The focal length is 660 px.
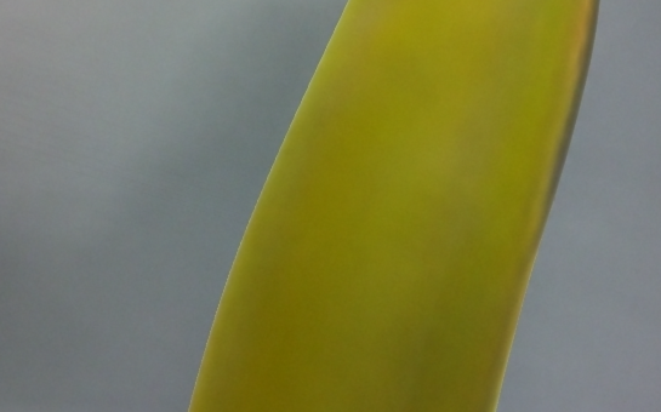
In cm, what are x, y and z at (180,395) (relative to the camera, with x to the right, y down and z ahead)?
(-3.9, 4.9, 17.3)

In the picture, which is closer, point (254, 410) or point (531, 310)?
point (254, 410)

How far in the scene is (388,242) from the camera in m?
0.06

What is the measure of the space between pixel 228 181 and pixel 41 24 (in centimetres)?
7.0

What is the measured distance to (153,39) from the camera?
184 millimetres

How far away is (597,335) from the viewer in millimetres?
168

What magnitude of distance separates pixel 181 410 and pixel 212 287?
3.2cm

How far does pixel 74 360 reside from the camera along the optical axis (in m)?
0.18

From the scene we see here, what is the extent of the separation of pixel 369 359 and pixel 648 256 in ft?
0.43

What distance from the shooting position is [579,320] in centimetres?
16.9

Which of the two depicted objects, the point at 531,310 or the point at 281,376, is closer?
the point at 281,376

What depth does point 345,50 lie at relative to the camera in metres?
0.08

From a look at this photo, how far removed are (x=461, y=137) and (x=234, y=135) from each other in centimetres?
12.1

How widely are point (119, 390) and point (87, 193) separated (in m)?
0.05

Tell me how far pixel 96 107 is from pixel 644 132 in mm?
147

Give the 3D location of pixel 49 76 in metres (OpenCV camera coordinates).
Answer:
(-0.078, -0.036, 0.185)

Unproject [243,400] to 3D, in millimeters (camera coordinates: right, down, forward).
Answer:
(-9, 19, 66)

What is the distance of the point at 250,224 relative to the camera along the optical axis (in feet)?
0.25

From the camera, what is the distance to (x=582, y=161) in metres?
0.17

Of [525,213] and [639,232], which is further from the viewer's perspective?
[639,232]

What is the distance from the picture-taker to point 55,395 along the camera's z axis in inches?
6.92
